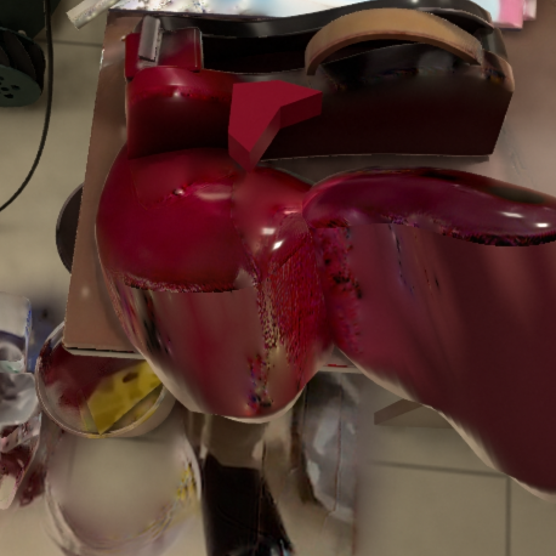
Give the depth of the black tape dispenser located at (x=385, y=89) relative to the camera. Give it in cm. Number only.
39.1
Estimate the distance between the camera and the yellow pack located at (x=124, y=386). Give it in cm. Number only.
93.7
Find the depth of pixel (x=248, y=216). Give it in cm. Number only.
38.4
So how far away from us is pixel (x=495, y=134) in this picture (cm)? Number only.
42.3
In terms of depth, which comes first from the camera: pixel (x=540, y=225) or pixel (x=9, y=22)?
pixel (x=540, y=225)
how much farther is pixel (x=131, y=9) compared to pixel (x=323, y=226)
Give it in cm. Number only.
7.1
